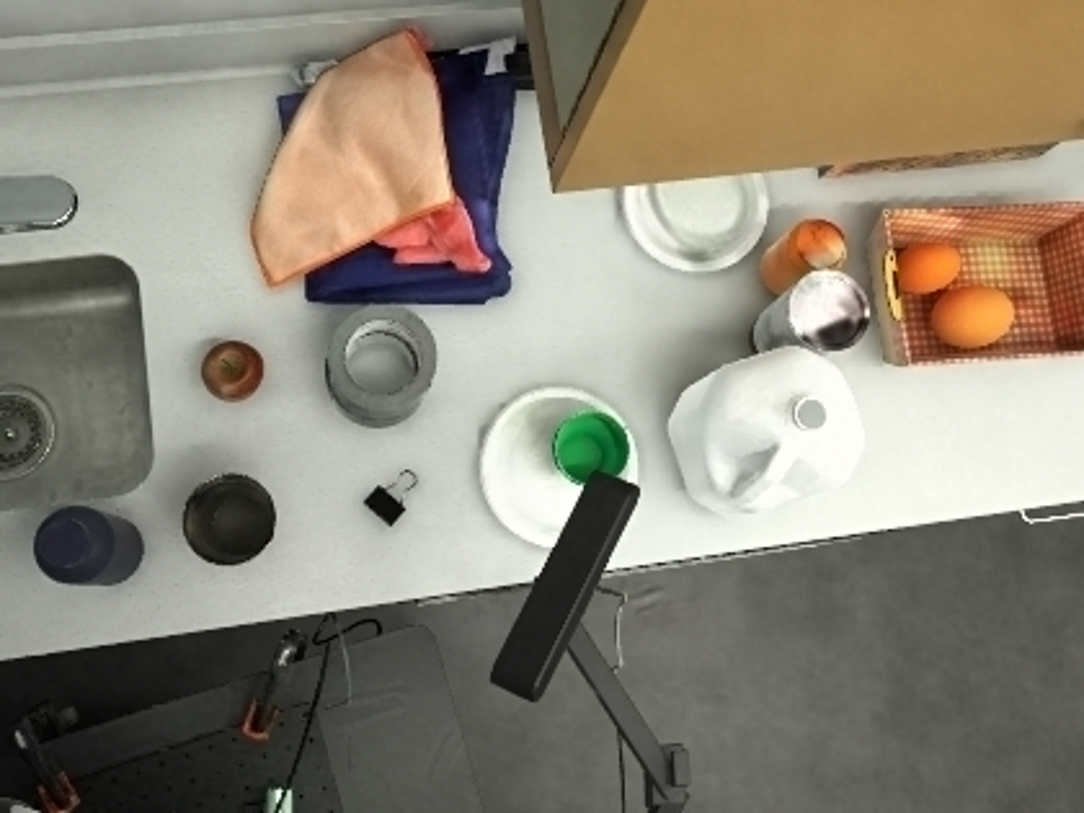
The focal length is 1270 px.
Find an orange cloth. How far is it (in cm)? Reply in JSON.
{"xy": [323, 187], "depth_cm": 139.1}
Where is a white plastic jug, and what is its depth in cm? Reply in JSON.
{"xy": [729, 452], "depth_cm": 128.3}
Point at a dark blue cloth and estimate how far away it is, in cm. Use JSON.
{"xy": [354, 272], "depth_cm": 140.9}
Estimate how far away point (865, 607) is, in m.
2.311
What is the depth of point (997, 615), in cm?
233.8
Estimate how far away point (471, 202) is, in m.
1.427
